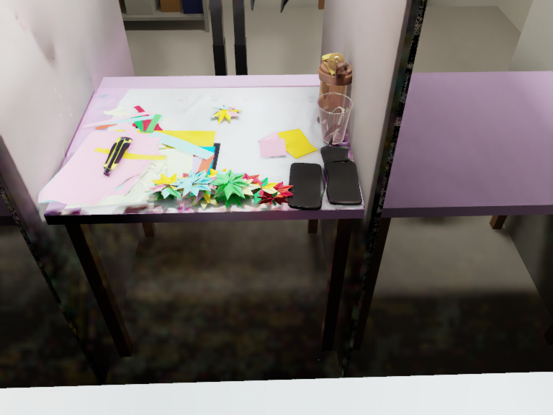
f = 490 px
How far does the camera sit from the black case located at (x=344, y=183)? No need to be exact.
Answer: Maybe 1.3 m.
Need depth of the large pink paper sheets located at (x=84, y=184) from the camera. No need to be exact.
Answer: Maybe 1.3 m.
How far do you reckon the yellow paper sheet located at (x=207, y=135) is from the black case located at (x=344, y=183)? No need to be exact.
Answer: Approximately 0.4 m.
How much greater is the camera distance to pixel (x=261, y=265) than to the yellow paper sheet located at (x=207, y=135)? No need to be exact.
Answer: By about 0.6 m.
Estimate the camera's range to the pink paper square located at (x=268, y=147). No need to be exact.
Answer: Estimated at 1.4 m.
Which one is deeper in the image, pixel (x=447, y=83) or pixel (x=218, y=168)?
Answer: Pixel (x=447, y=83) is further away.
